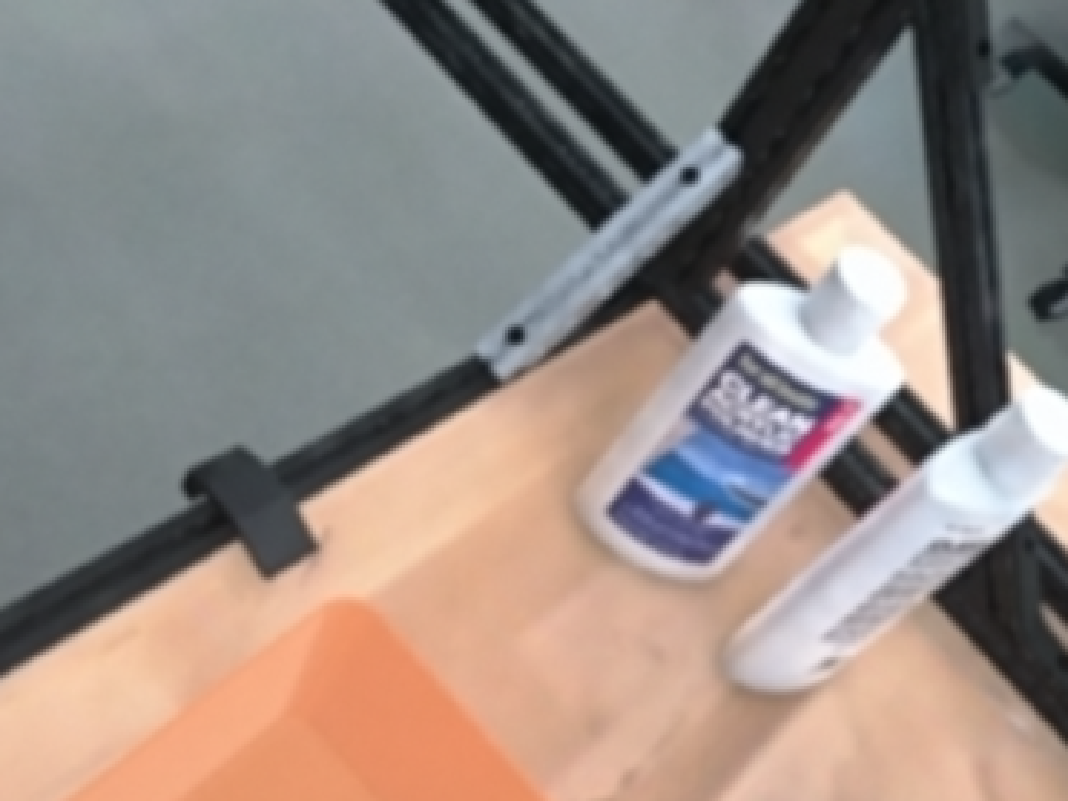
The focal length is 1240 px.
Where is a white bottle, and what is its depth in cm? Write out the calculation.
Position in the image: (693, 449)
Opposite edges: (666, 381), (800, 489)
Apparent size = sqrt((800 - 666)^2 + (489 - 381)^2) = 172 px
Physical size ≈ 6.9 cm
Depth = focal length * physical size / apparent size = 1240 * 6.9 / 172 = 49.7 cm
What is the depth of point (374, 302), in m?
1.62
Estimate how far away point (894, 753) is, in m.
0.51
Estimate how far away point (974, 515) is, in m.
0.41
